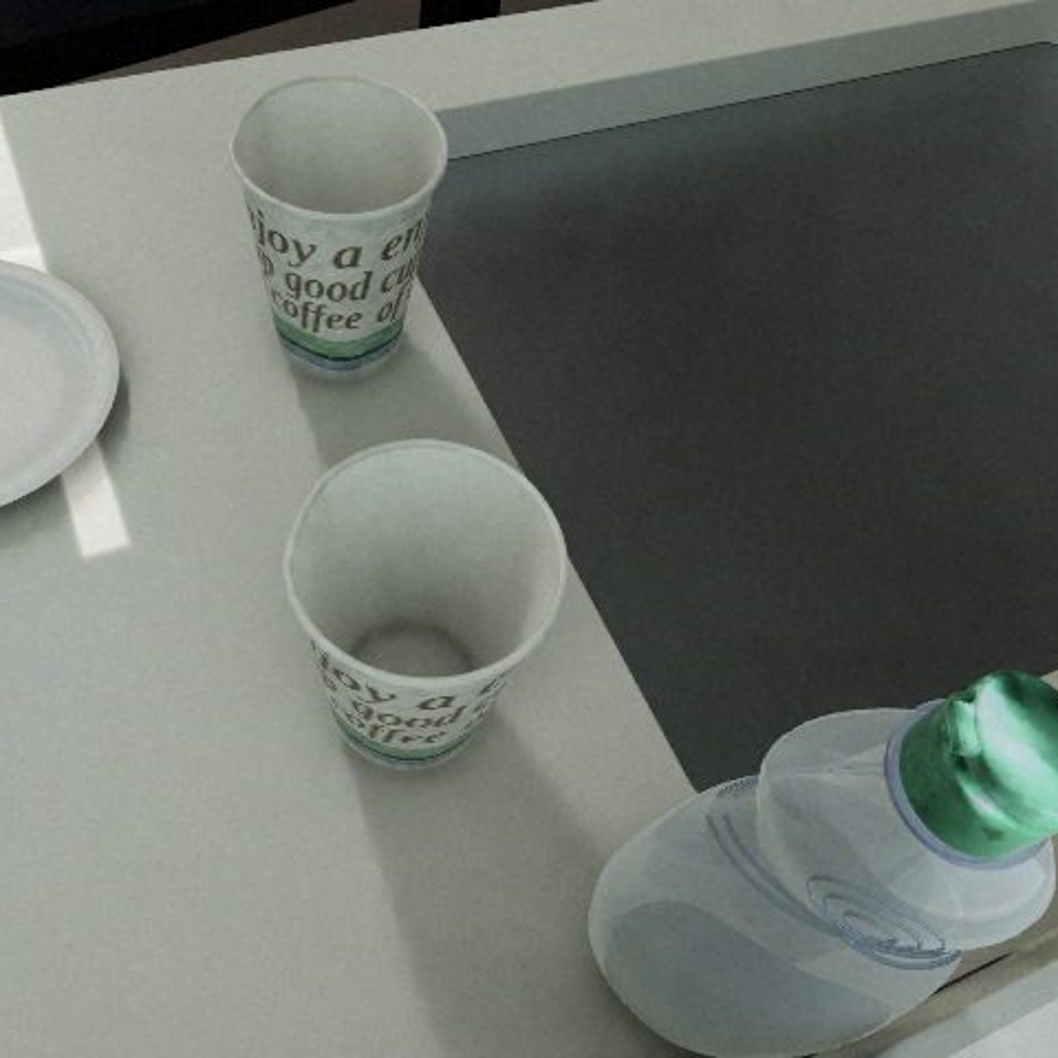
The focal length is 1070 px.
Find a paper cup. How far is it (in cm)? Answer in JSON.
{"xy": [316, 190], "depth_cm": 49.0}
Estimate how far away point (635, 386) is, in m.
0.575
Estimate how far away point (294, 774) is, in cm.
40.4
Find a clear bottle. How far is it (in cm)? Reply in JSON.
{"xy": [902, 843], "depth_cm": 20.7}
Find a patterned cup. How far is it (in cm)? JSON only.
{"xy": [474, 569], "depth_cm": 39.2}
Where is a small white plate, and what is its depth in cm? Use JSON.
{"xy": [16, 342], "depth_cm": 50.1}
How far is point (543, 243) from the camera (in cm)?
62.8
